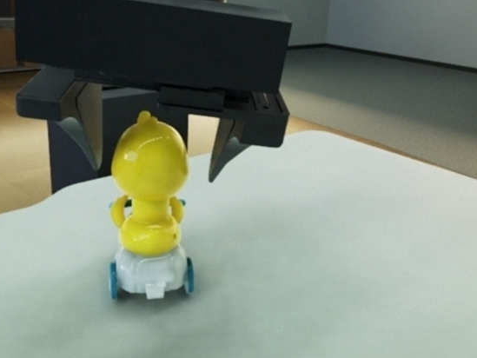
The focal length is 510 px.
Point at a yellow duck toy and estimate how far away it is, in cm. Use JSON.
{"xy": [149, 168], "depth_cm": 31.6}
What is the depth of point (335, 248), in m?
0.426
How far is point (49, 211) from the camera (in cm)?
46.4
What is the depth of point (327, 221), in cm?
47.3
